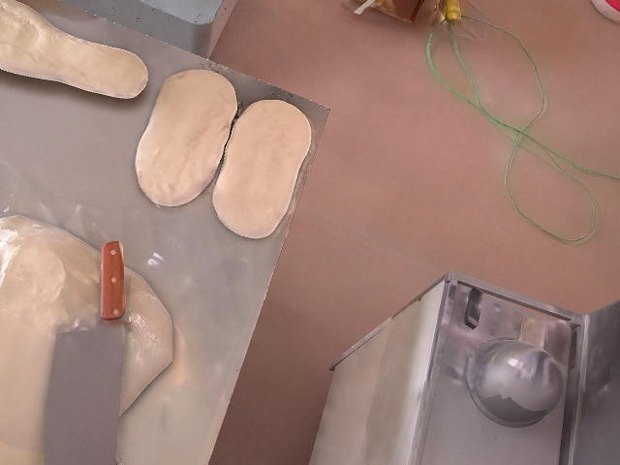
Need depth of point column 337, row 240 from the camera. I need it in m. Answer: 1.94 m
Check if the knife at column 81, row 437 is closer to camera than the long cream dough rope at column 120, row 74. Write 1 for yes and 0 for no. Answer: 1
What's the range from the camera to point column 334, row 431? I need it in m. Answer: 1.46 m
